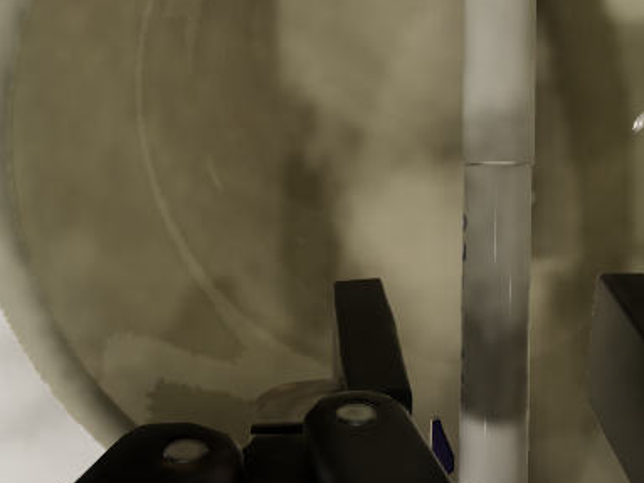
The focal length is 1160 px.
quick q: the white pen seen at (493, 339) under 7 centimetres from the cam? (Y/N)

N

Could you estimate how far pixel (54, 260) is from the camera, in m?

0.157 metres

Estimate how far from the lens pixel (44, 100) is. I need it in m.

0.152 metres

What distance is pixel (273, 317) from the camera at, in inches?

7.9 inches

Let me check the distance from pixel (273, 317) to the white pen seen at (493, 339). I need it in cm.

4.7 centimetres

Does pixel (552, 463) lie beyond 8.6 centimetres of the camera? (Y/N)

Y

